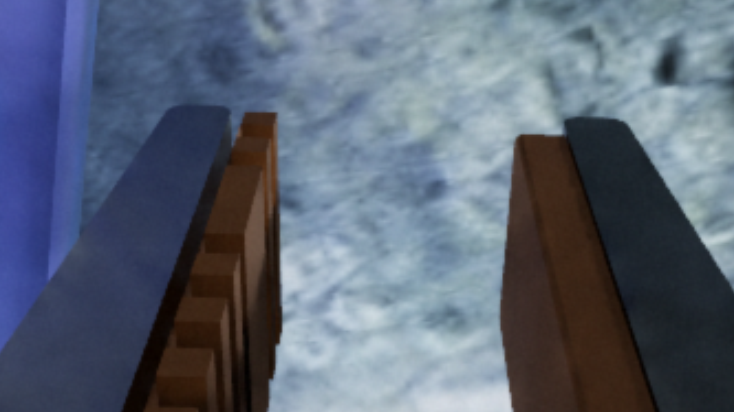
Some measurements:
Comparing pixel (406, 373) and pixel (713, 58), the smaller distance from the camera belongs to pixel (713, 58).
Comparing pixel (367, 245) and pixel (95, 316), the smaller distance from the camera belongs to pixel (95, 316).
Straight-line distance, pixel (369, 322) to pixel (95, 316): 0.108 m.
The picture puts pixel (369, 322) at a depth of 0.155 m.
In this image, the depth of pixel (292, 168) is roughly 0.145 m.
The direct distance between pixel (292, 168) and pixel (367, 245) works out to 0.015 m.
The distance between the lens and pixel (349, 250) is 0.150 m.
